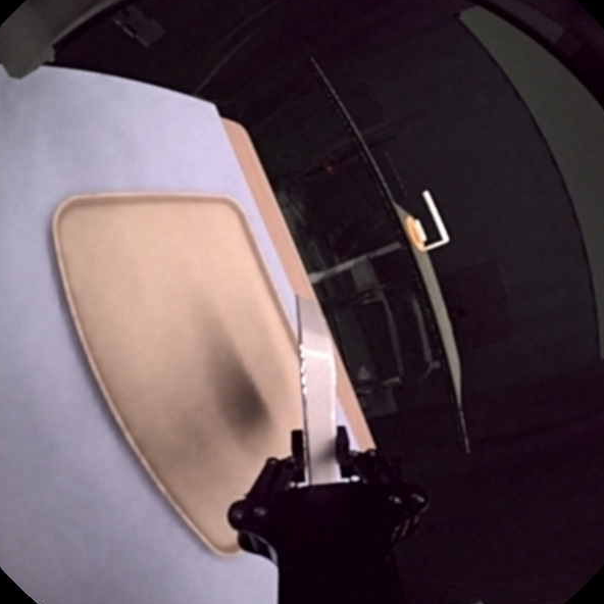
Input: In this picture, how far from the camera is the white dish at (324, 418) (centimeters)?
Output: Roughly 14.7 centimeters from the viewpoint.
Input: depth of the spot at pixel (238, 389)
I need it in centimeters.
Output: Roughly 28.7 centimeters from the viewpoint.
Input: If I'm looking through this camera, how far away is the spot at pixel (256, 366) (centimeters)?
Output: The camera is 32.1 centimeters from the spot at pixel (256, 366).
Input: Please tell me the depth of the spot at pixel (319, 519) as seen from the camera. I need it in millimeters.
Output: 92 millimeters.
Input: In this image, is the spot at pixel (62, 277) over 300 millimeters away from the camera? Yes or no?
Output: no
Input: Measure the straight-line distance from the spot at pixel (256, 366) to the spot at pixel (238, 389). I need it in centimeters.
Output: I'd say 4.1 centimeters.
